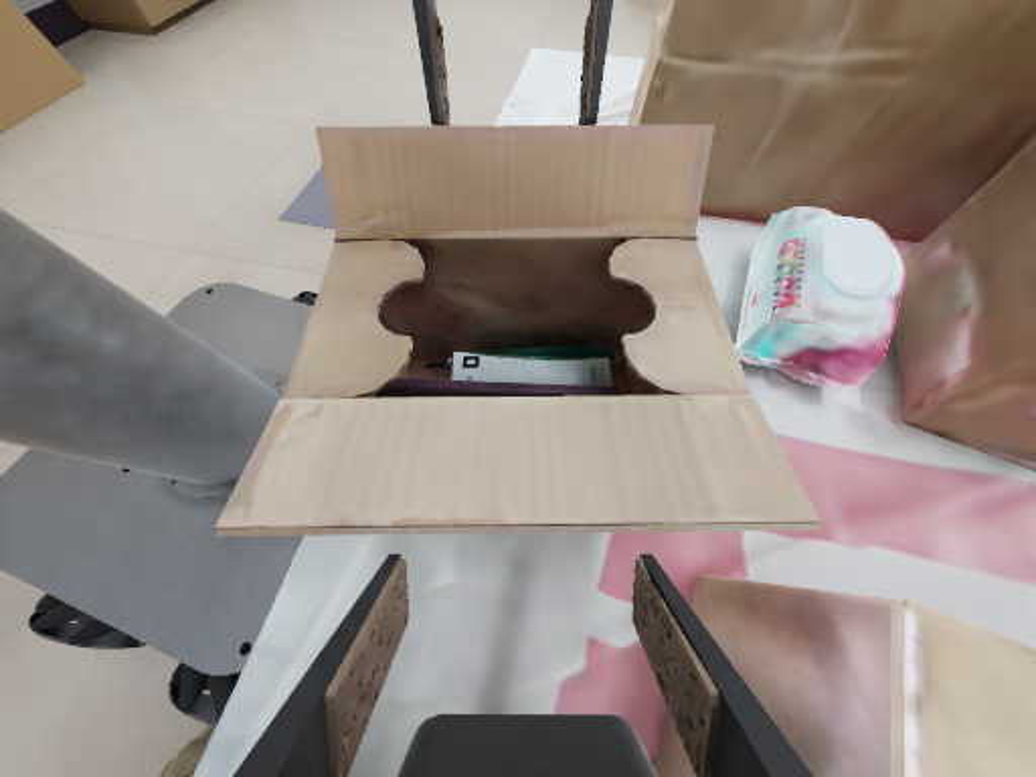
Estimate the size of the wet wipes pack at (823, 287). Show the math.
True size ≈ 14.3 cm
Endpoints: (801, 380), (840, 216)
Size in the image = √((840 − 801)² + (380 − 216)²) = 169 px
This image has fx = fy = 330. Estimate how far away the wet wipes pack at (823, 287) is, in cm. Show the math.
Distance from the camera = focal length × true size ÷ size in the image = 330 × 14.3 ÷ 169 = 27.9 cm
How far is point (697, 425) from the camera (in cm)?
13.6
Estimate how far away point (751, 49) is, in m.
0.28
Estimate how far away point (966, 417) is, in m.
0.26
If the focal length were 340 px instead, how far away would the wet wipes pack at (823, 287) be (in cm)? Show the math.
Distance from the camera = focal length × true size ÷ size in the image = 340 × 14.3 ÷ 169 = 28.8 cm
